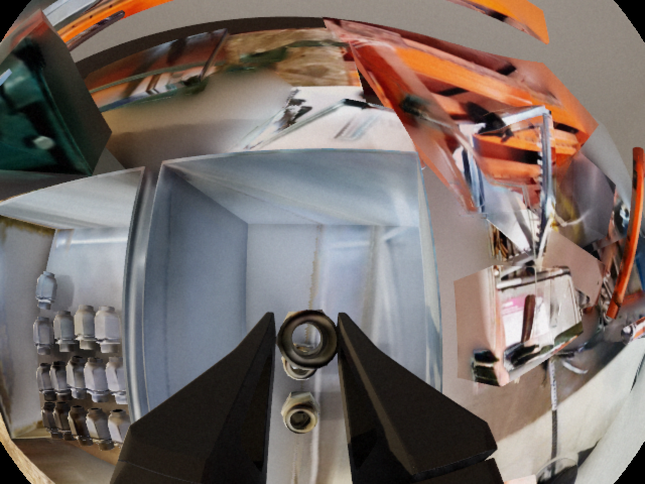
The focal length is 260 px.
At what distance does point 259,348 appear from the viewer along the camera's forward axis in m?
0.072

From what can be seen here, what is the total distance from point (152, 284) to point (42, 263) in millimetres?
289

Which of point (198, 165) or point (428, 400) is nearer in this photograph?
point (428, 400)

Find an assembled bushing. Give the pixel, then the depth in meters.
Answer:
[43,326], 0.161 meters

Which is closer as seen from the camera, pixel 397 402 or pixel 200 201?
pixel 397 402

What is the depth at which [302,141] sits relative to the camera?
0.271 meters

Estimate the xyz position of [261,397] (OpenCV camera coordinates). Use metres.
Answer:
(-0.022, 0.057, 0.082)

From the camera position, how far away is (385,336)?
21.2 cm

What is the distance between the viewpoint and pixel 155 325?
101mm

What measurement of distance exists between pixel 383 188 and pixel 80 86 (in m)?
0.214

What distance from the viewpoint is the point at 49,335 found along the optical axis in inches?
6.52

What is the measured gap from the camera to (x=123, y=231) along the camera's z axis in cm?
22.4

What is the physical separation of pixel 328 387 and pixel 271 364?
5.12 inches

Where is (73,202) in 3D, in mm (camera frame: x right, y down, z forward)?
(-193, -31, 135)

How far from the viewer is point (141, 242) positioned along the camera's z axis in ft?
0.361

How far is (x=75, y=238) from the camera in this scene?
21.6 centimetres

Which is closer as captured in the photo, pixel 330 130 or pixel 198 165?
pixel 198 165
